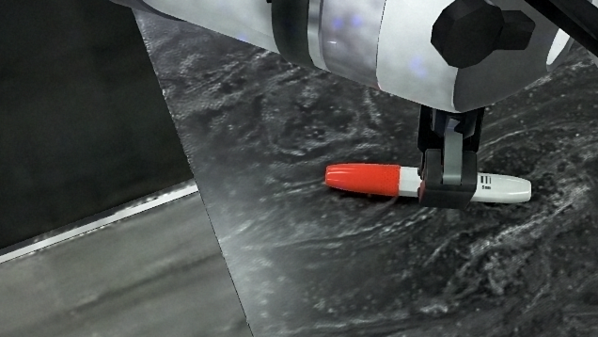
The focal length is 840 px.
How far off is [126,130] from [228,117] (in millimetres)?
1228

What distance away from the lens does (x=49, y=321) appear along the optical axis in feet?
5.24

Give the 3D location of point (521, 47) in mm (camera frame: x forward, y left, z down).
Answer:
(105, -28, -15)

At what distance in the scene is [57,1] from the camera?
6.627 ft

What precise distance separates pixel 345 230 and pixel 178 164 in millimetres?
1219

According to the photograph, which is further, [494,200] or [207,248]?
[207,248]

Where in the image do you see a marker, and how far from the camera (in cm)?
(487, 191), 56.4 cm

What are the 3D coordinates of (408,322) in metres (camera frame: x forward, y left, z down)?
(0.535, -0.070, 0.098)

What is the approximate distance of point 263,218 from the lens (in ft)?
1.91

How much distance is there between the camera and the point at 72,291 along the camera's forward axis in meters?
1.63

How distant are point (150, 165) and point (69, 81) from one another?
1.013 feet

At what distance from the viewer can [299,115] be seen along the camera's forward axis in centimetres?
62.2

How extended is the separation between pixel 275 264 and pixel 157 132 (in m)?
1.28

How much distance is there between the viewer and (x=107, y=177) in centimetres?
175.3

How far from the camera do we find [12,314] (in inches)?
63.42

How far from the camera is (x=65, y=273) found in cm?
164.7

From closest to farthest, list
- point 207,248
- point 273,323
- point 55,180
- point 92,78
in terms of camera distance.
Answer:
point 273,323, point 207,248, point 55,180, point 92,78

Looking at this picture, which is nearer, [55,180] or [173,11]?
[173,11]
